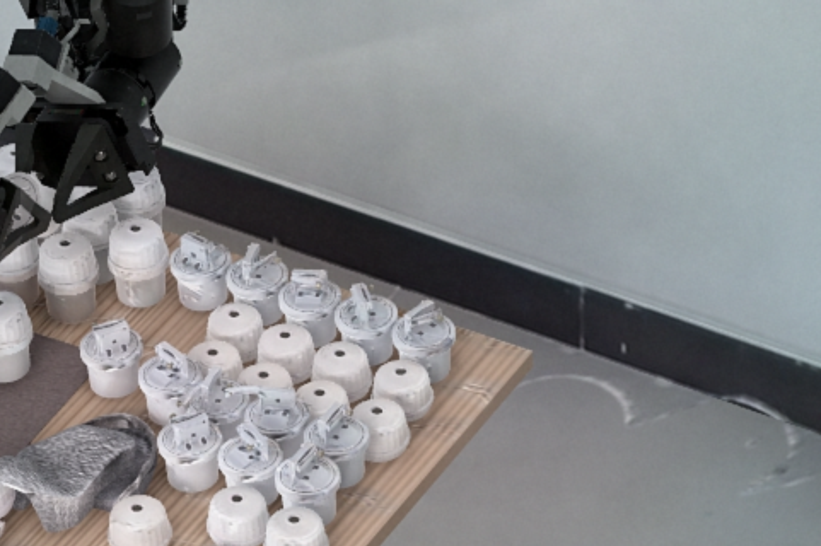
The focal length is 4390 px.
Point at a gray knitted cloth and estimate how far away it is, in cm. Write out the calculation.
Location: (60, 493)
Edge pixels: (54, 435), (87, 513)
Size in the image = √((87 - 54)² + (513 - 435)²) = 85 px
Actual size ≈ 6.7 cm
Distance from the camera = focal length · actual size / size in the image = 4390 · 6.7 / 85 = 346.0 cm
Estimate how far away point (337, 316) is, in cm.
345.6
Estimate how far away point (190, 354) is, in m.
3.44
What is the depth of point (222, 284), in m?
3.52
